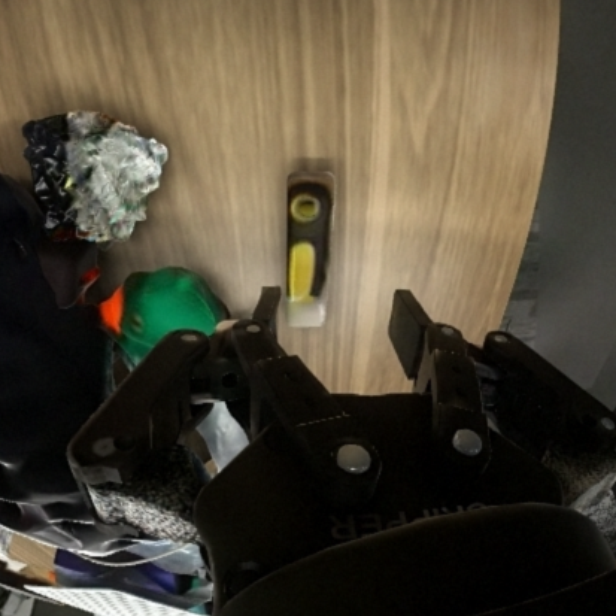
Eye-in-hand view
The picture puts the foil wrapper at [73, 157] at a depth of 171 mm.
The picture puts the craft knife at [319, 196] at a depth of 217 mm.
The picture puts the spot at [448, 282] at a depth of 278 mm.
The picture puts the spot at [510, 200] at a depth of 241 mm.
